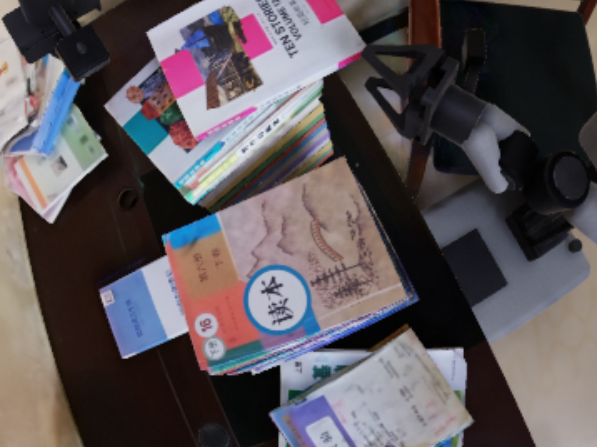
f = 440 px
Can you tell how far the language textbook at 294,247 is from the camera? Answer in cm. Leave out the unit.
=> 52
Camera distance of the surface at 60,429? Answer in cm. Leave out the unit.
=> 74
Can you tell if the surface at 512,259 is closer to the camera than the surface at 202,129? Return a boolean.
=> false
Say the depth of the surface at 551,431. Answer in cm. Leave out the unit.
=> 124
Depth reading at the surface at 234,219? Answer in cm. Leave out the unit.
=> 54
How far is the surface at 85,367 from me, looking through this camera? Answer in cm. Leave out the unit.
=> 79
